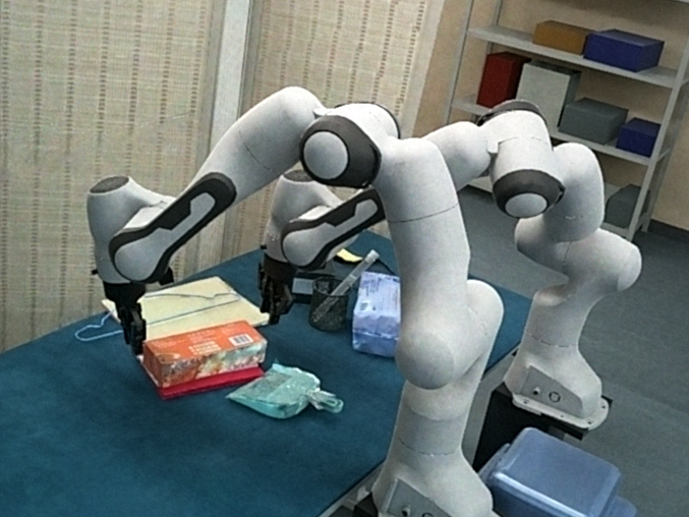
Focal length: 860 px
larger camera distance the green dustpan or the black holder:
The black holder
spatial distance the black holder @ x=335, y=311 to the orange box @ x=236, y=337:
0.27 m
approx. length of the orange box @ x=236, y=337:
0.24 m
